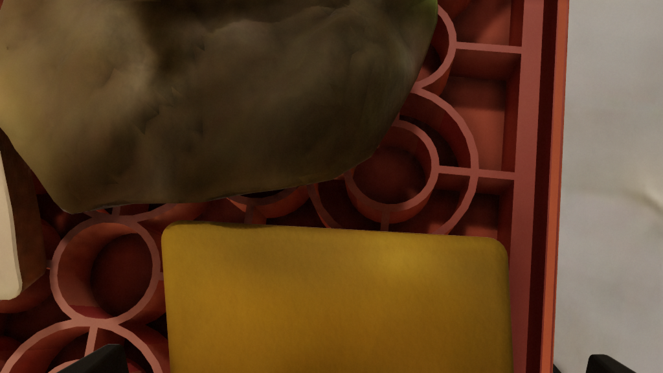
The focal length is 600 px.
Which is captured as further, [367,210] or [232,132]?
[367,210]

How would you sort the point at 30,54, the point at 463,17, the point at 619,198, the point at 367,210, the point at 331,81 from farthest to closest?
the point at 619,198 > the point at 463,17 > the point at 367,210 > the point at 30,54 > the point at 331,81

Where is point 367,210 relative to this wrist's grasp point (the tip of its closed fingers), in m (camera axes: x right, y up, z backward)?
(0.006, 0.029, -0.052)

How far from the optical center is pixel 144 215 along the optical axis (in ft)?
0.528

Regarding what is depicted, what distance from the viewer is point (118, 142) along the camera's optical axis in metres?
0.112

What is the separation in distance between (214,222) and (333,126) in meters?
0.031

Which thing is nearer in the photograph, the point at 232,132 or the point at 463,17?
the point at 232,132

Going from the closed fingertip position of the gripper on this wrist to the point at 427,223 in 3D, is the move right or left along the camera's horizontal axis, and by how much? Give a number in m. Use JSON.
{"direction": "right", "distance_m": 0.024}

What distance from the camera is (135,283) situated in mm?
176

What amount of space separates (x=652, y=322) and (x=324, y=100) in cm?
78.0

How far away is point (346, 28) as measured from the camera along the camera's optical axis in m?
0.108

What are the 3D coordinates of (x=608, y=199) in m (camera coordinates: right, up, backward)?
(0.361, -0.016, -0.782)

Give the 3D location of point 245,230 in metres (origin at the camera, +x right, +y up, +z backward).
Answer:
(-0.017, -0.009, -0.116)

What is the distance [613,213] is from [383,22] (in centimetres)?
75.2

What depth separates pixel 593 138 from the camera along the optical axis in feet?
2.623

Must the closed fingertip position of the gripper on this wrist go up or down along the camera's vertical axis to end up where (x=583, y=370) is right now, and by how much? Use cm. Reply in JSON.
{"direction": "down", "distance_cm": 19.0}

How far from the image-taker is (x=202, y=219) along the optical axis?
0.179m

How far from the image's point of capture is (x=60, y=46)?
0.126 metres

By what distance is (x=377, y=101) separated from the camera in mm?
111

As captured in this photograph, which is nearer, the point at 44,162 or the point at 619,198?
the point at 44,162

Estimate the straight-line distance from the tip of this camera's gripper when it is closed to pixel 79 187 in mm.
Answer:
63

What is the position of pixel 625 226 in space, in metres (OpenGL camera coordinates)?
(0.379, -0.052, -0.773)

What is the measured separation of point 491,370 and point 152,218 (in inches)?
3.79

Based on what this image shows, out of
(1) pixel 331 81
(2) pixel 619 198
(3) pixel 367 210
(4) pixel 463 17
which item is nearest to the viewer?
(1) pixel 331 81

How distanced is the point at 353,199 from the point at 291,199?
17mm

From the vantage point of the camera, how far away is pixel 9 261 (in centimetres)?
13.3
